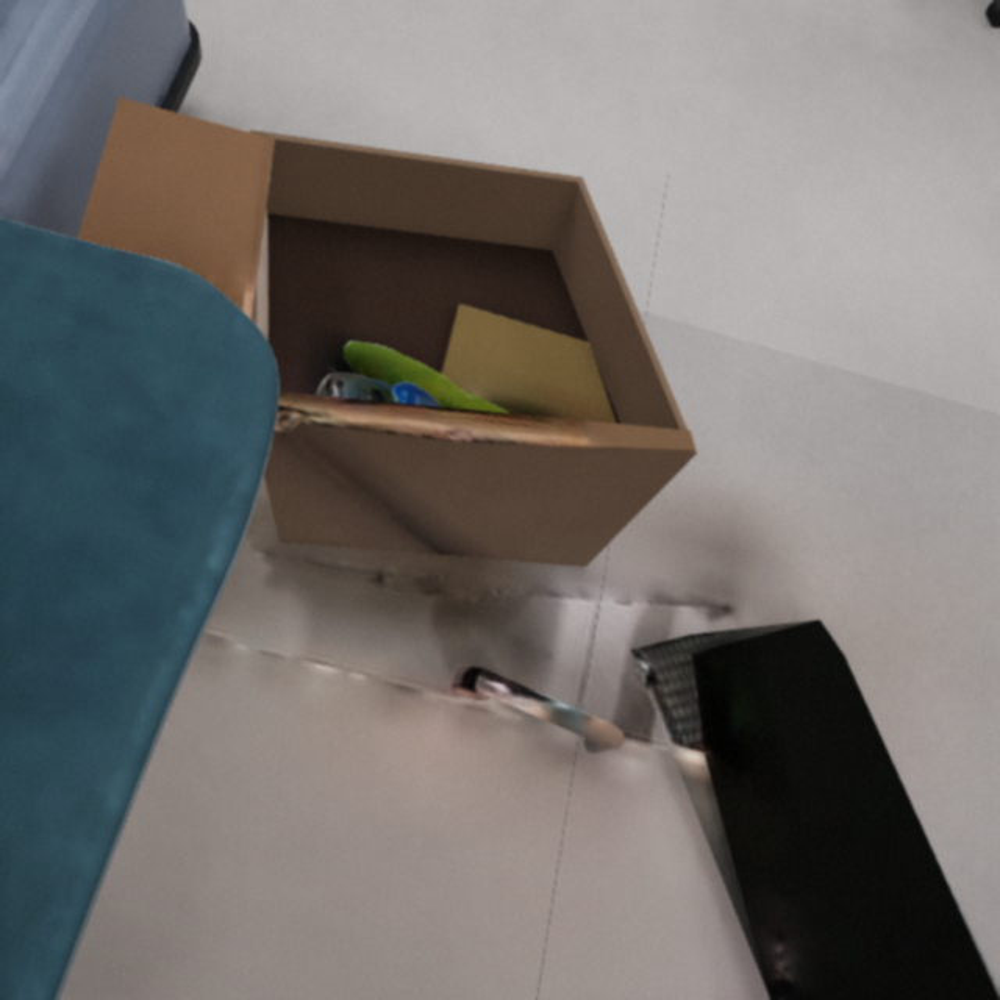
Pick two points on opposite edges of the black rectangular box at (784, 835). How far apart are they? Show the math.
True size ≈ 25.1 cm
Edge pixels: (715, 863), (904, 788)
Size in pixels = √((904 - 715)² + (863 - 788)²) = 203 px
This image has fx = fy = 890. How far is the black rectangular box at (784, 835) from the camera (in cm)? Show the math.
Distance = focal length × true size / size in pixels = 890 × 25.1 / 203 = 110.0 cm
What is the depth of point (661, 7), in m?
1.501
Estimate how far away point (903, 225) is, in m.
1.429
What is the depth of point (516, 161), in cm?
134.5
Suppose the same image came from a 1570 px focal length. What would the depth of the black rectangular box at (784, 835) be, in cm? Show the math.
Distance = focal length × true size / size in pixels = 1570 × 25.1 / 203 = 194.1 cm
